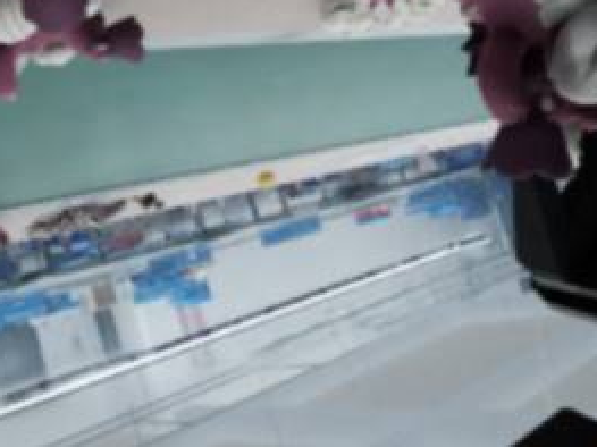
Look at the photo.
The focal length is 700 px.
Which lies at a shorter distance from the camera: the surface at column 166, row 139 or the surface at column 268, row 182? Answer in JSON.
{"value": "surface at column 166, row 139"}
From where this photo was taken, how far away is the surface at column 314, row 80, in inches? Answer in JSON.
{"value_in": 29.3}
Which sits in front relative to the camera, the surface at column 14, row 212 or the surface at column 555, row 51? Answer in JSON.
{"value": "surface at column 555, row 51"}
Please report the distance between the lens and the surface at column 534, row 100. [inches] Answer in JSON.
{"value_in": 6.7}
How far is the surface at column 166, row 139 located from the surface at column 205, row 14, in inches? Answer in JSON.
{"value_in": 15.8}
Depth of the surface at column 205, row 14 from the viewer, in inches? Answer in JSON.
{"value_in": 17.4}
